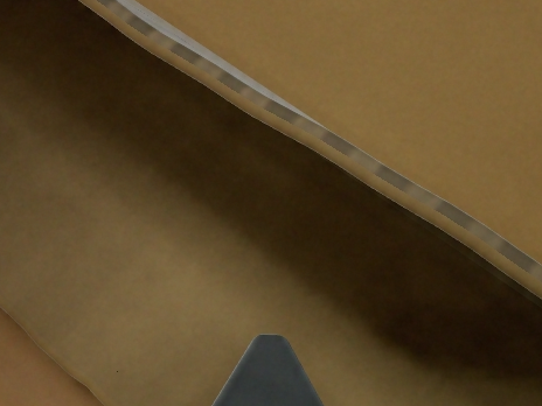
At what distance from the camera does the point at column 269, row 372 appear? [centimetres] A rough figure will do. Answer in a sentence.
Measured from the camera, the point at column 269, row 372 is 10 cm away.
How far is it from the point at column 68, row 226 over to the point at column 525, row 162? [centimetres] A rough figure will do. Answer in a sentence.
The distance from the point at column 68, row 226 to the point at column 525, row 162 is 9 cm.
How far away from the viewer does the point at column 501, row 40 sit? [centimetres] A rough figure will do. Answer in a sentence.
The point at column 501, row 40 is at a depth of 16 cm.
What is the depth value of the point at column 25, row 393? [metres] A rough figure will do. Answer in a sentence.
The z-distance from the camera to the point at column 25, row 393 is 0.13 m.
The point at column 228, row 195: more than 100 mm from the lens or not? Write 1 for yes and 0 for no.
1
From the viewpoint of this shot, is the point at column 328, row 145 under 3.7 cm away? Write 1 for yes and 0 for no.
0
